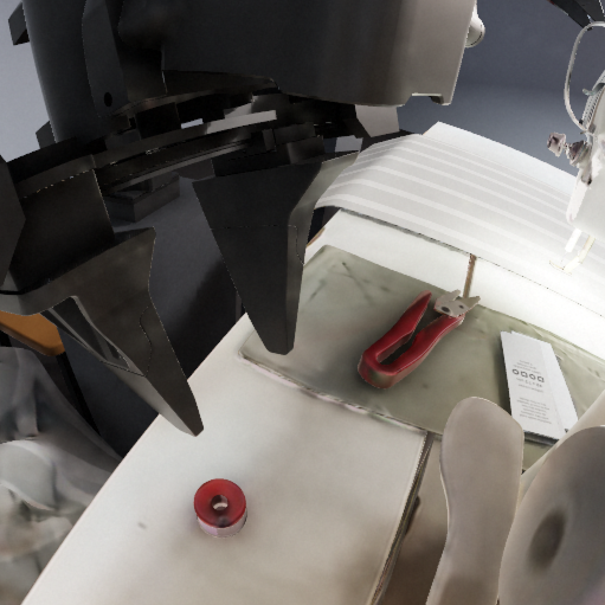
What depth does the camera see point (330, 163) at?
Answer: ~12.8 centimetres
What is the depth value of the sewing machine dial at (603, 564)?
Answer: ~3.3 centimetres
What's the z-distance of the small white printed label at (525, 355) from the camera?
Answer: ~23.4 centimetres
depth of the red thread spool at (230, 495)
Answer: ~14.6 centimetres
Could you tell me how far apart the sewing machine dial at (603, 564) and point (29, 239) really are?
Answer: ~10.1 centimetres
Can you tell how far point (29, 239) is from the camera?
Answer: ~6.8 centimetres
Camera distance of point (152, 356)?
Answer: ~10.3 centimetres
